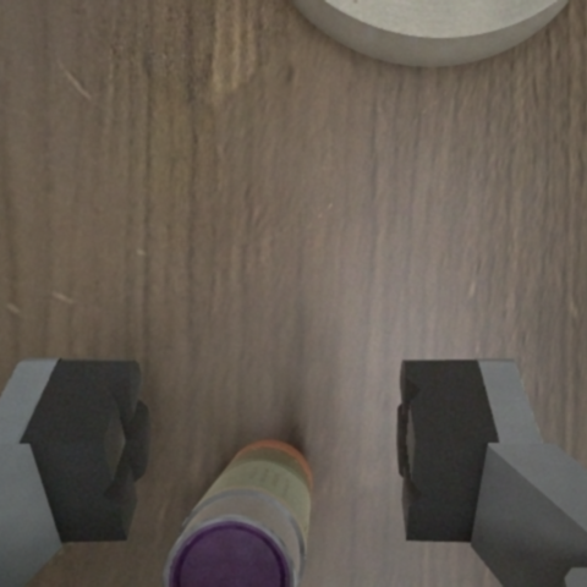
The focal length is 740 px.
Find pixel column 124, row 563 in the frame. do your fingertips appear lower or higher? higher
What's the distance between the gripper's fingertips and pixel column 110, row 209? 149 mm
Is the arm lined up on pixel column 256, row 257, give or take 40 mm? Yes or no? no
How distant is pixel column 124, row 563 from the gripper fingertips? 152 mm
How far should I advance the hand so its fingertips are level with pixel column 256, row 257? 121 mm
